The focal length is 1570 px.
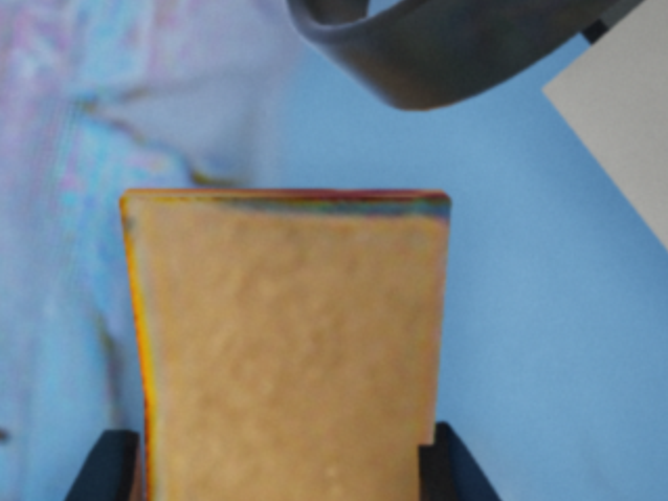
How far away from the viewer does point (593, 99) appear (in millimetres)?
183

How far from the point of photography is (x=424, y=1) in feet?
0.44

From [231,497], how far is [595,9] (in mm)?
89

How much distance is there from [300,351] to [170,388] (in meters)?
0.02

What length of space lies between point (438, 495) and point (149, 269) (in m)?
0.04

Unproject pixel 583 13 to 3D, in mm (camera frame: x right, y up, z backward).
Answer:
(20, 19, -128)

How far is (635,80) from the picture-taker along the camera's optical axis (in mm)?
184

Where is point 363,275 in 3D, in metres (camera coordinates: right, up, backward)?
(0.003, -0.003, -0.189)

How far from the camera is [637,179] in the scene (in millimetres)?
185

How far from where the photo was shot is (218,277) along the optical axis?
0.618ft

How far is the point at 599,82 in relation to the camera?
0.600 ft

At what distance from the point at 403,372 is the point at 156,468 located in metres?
0.03

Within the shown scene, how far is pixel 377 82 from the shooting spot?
149 mm

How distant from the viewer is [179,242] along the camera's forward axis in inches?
7.38

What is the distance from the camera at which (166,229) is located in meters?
0.19

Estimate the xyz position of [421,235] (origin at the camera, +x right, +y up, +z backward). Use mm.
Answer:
(10, 2, -189)

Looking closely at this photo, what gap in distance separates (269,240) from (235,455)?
0.03 meters

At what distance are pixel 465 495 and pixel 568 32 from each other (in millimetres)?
70
